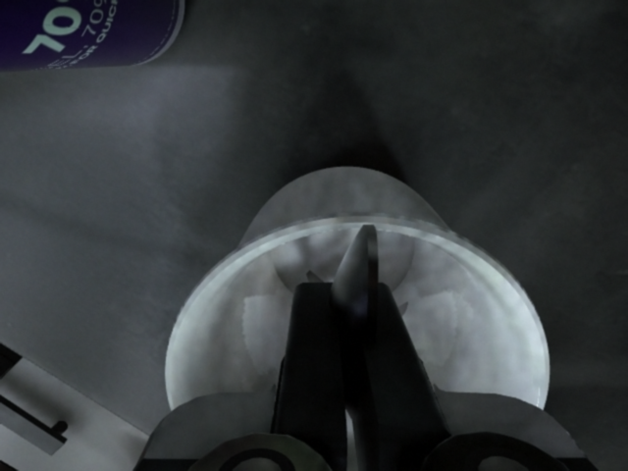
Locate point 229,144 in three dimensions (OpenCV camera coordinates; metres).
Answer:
(-0.035, -0.037, 0.181)

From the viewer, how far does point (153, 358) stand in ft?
0.730

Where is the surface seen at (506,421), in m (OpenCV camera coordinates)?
(0.019, 0.019, 0.044)

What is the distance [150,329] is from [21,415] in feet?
4.591

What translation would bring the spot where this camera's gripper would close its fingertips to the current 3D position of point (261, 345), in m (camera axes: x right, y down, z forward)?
(-0.024, 0.021, 0.080)

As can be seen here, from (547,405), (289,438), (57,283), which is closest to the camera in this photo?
(289,438)

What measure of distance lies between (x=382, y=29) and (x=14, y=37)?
0.122m

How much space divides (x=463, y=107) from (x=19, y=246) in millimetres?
203

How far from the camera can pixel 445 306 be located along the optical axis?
155 millimetres

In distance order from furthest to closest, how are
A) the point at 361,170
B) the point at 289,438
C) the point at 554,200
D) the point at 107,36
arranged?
1. the point at 554,200
2. the point at 361,170
3. the point at 107,36
4. the point at 289,438

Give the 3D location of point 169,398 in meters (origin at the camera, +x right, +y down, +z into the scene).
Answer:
(-0.035, 0.040, 0.107)

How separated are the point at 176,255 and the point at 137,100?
0.224 ft

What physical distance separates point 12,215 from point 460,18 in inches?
7.99

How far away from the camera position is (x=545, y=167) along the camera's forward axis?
0.596ft

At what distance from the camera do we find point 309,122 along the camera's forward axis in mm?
177

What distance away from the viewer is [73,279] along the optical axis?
20.6 centimetres

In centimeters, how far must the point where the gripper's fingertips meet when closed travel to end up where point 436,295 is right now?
9.7

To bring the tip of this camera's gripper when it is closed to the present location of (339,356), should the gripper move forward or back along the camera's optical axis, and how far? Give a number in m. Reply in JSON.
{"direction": "back", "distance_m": 0.027}

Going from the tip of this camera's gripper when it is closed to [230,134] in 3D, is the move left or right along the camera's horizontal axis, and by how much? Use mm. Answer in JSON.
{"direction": "left", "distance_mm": 39}

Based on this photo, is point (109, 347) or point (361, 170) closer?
point (361, 170)

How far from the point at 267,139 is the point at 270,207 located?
53 millimetres

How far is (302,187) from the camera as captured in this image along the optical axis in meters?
0.136

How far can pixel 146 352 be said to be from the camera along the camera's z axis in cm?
22.1

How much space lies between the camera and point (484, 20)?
0.530 ft

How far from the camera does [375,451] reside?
0.140 ft

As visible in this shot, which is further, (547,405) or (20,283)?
(547,405)

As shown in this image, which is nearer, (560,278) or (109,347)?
(560,278)
